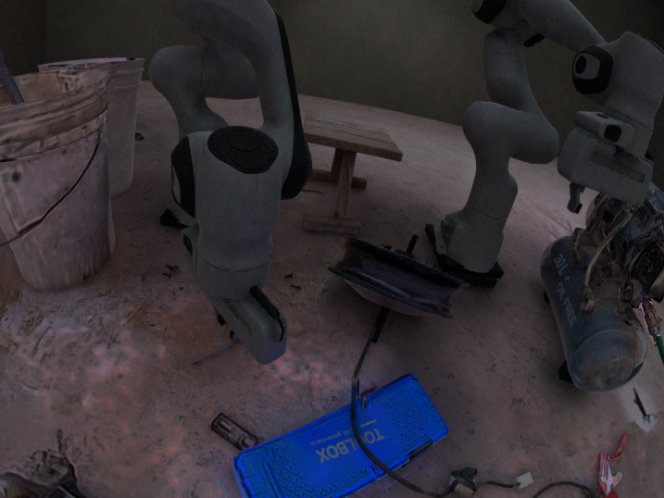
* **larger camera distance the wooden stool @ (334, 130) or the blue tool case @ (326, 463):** the wooden stool
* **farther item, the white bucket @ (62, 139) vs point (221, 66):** point (221, 66)
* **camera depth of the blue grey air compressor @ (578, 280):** 68.5 centimeters
